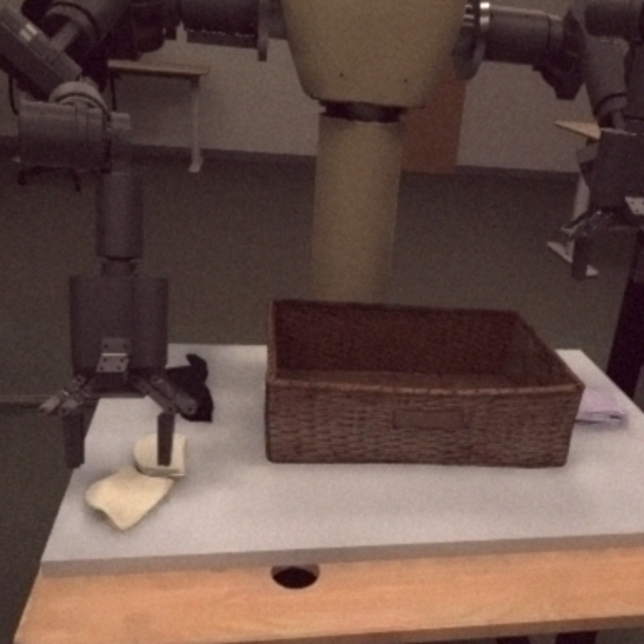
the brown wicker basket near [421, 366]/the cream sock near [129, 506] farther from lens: the brown wicker basket
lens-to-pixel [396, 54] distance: 1.188 meters
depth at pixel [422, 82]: 1.216 meters
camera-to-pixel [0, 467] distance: 1.905 meters
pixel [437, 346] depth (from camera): 1.094 meters
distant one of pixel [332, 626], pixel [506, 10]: pixel [506, 10]
